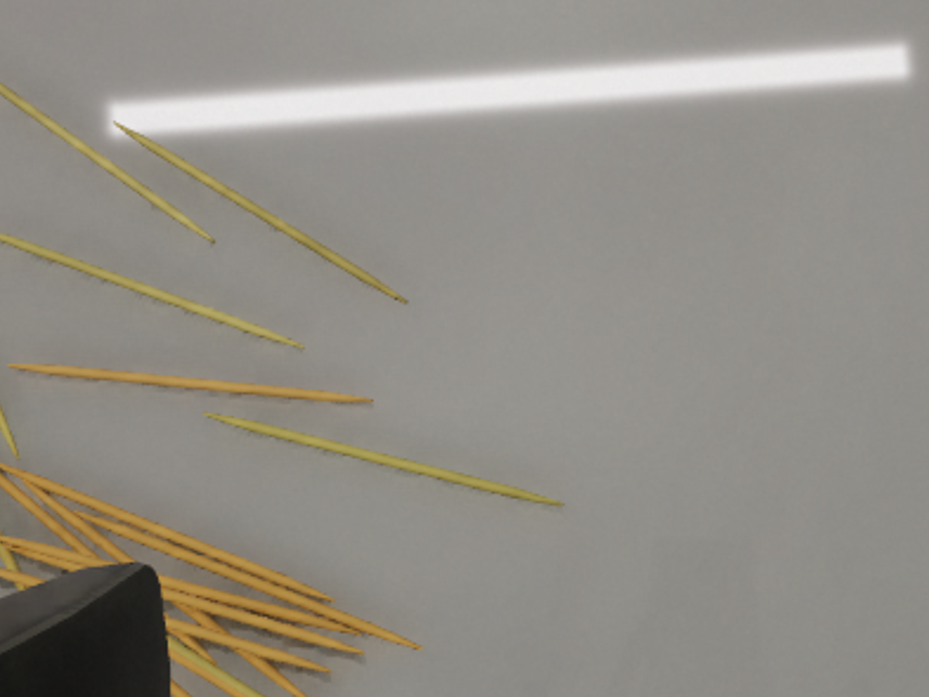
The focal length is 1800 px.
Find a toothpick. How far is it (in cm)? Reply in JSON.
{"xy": [438, 471], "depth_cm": 29.1}
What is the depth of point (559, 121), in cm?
31.1
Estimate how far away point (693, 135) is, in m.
0.309
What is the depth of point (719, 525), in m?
0.290
